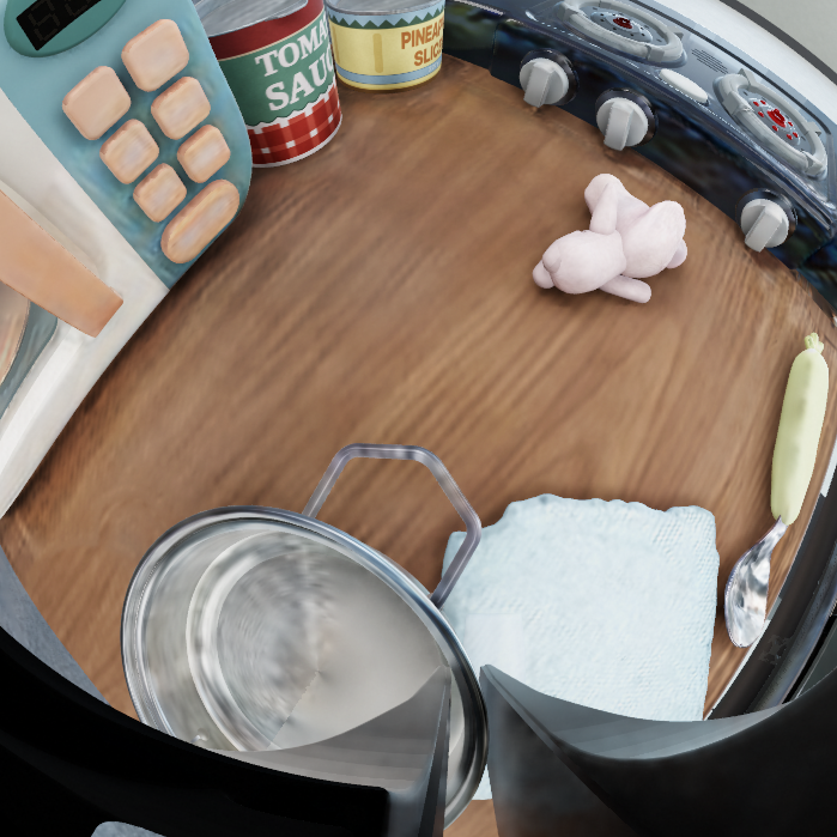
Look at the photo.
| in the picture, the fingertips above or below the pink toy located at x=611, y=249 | below |
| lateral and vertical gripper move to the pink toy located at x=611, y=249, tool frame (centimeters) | right by 6; up by 11 |
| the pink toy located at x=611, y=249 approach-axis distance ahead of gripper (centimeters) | 9 |
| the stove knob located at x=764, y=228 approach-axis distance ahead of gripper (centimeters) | 11 |
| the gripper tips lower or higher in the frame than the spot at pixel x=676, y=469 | lower |
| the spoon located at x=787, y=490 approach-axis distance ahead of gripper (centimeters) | 5 |
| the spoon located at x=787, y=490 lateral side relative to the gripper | right |
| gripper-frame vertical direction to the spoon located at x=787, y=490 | up |
